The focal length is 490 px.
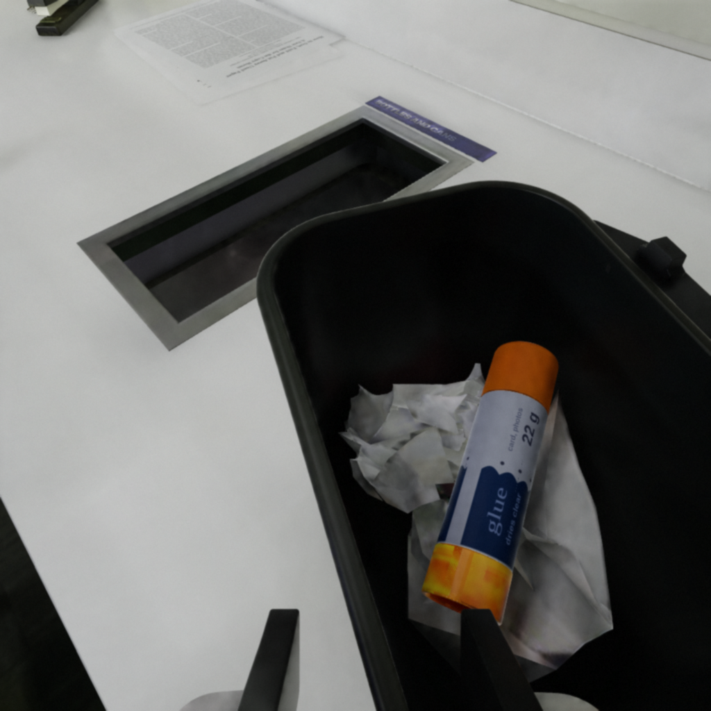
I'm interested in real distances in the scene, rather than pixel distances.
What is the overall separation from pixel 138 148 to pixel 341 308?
43.3cm

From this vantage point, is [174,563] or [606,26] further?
[606,26]

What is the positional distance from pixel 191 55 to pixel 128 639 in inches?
27.32

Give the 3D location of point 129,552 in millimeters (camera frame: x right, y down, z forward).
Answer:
(-127, 111, 274)

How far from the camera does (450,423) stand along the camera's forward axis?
0.723 ft

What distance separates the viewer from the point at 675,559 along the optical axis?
178 millimetres

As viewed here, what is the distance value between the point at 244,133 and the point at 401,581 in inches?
19.11

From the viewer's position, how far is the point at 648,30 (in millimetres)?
443

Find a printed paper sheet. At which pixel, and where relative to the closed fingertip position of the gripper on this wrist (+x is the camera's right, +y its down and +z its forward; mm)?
[190, 34], offset (-244, -535, 581)

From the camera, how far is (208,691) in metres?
0.235

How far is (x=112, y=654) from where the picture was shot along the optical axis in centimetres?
24.5

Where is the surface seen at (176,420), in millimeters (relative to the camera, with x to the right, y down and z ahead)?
(-120, 43, 325)

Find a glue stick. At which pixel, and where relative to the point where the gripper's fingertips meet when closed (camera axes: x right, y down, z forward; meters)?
(491,465), offset (0.042, -0.033, 0.052)

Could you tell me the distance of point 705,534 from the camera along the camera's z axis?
0.163m

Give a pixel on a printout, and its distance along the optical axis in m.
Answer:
(199, 86), 0.607 m

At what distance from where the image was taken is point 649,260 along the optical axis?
6.71 inches

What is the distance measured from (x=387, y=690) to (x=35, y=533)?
27.0 centimetres

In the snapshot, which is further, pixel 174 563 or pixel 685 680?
pixel 174 563

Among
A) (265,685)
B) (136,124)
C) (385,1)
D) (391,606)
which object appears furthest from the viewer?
(385,1)

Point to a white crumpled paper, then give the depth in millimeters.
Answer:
(437, 419), 223 millimeters

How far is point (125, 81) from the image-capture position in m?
0.624
